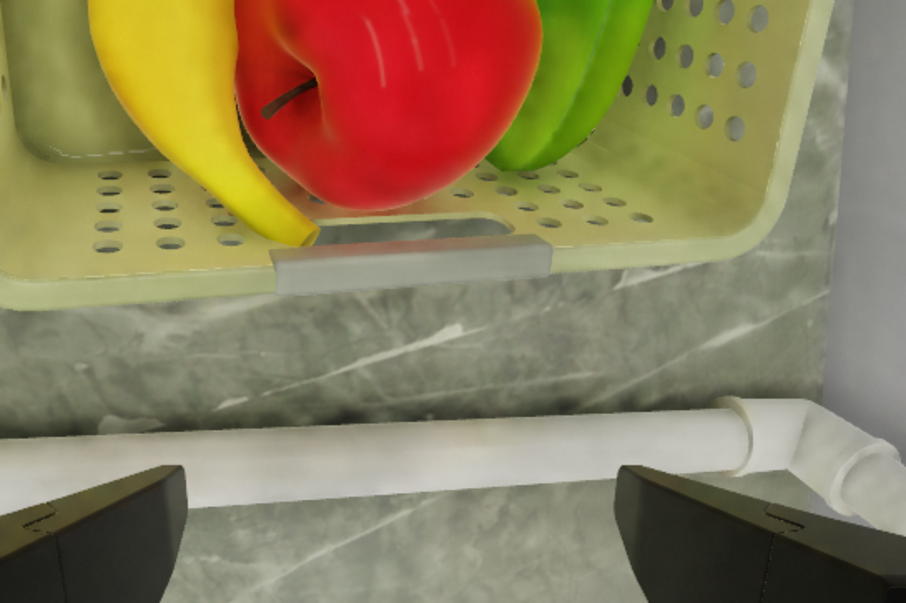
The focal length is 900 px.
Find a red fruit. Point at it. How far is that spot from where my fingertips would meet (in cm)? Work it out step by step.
Where the fingertips would meet: at (401, 483), depth ≈ 16.7 cm
Red fruit: at (353, 20), depth ≈ 19.9 cm
Ahead = object depth - fingertip depth = 19.9 - 16.7 = 3.2 cm
Right of the fingertips ≈ -1.0 cm
Down from the fingertips ≈ -9.7 cm
Distance = sqrt(ahead^2 + right^2 + down^2) = sqrt(3.2^2 + (-1.0)^2 + (-9.7)^2) = 10.3 cm
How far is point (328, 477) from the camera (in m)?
0.300
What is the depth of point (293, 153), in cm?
23.4
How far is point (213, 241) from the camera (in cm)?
21.6
